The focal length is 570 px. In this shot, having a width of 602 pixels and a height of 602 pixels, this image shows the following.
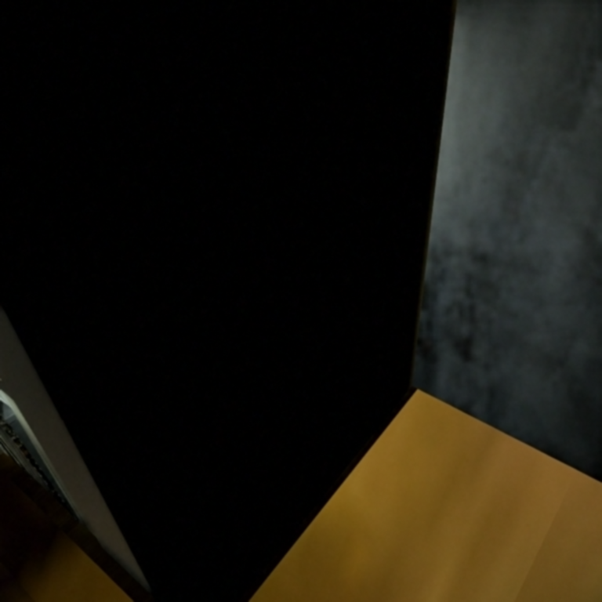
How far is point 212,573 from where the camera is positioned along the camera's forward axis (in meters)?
2.277

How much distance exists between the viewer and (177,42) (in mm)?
1188

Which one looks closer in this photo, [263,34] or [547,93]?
[263,34]

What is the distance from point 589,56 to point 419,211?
34.64 inches

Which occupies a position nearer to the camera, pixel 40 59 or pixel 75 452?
pixel 40 59

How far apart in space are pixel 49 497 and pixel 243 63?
2625 millimetres

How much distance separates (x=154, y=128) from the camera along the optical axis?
1225 millimetres

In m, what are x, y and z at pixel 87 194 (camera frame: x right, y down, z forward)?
(-0.433, -0.215, 1.154)

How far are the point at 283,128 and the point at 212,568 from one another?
1.713 metres

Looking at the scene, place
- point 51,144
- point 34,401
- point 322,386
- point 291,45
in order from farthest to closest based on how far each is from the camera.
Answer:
point 322,386 → point 34,401 → point 291,45 → point 51,144

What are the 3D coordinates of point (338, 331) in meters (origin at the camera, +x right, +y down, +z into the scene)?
(0.154, 0.128, 2.352)

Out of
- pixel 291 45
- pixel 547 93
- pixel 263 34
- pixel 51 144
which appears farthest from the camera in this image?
pixel 547 93

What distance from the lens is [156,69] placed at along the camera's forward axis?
1.172 m

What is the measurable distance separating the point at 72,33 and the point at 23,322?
0.559 meters

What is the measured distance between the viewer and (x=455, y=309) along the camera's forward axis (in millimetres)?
2919

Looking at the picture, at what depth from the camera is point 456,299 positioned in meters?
2.878

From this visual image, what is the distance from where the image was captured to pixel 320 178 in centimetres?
181.0

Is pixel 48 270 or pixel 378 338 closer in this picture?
pixel 48 270

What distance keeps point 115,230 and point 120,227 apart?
0.043 feet

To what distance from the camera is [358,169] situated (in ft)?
6.499

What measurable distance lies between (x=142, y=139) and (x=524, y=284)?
6.362 feet

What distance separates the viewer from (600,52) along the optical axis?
189.0 centimetres

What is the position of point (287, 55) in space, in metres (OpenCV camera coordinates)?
(-0.035, -0.634, 1.469)
